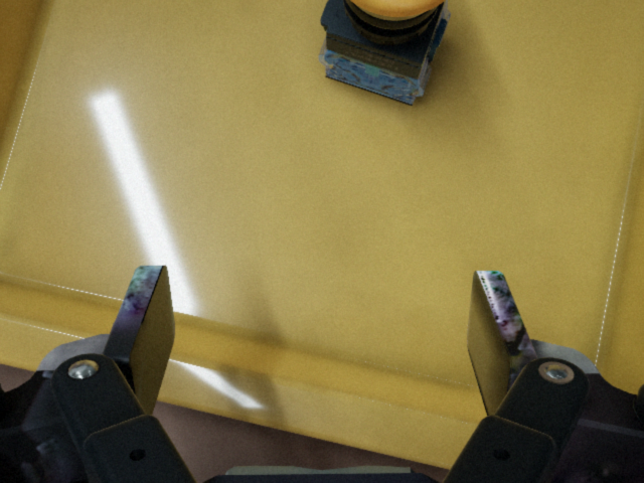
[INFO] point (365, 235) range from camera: 0.262m.
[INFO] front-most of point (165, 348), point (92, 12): Point (165, 348).
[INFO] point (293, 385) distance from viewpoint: 0.226m.
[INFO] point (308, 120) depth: 0.268m.
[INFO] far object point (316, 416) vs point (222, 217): Point (222, 217).
